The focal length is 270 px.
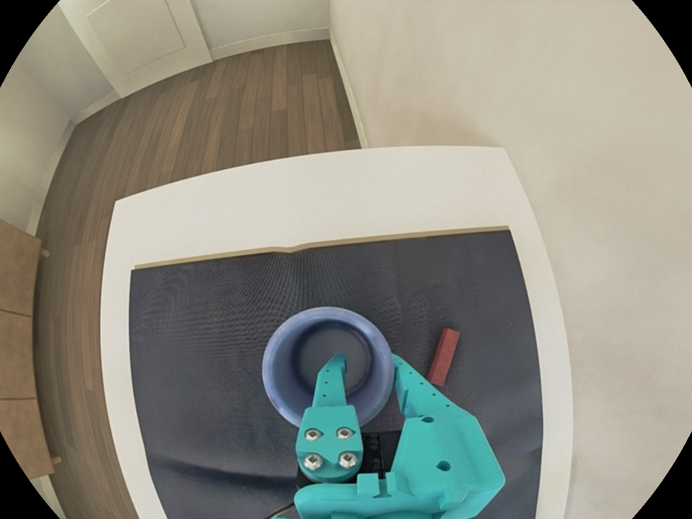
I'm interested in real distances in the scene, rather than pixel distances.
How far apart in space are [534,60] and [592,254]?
193 millimetres

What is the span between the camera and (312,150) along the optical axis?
1133 mm

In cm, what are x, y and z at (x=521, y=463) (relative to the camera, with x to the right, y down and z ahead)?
(16.9, 19.7, 16.3)

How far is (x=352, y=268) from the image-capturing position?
0.710 ft

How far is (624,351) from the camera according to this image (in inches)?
4.85

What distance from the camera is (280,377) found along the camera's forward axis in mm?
139

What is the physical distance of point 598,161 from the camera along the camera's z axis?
13.6 cm

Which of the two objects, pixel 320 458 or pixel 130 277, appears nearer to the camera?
pixel 320 458

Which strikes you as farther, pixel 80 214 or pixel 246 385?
pixel 80 214

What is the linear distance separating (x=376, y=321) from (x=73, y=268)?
5.784 feet

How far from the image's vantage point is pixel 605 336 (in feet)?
0.482

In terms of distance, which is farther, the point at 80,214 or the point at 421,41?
the point at 80,214

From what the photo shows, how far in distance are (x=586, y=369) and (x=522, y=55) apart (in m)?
0.320

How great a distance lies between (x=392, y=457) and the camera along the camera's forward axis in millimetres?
67

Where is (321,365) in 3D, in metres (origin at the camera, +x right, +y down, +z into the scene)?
(-0.018, 0.080, 0.189)

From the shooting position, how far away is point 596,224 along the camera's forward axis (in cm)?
15.3

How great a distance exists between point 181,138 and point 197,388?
148.6 centimetres

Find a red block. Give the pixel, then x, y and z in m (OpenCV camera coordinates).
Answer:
[445, 353], at (0.076, 0.072, 0.185)
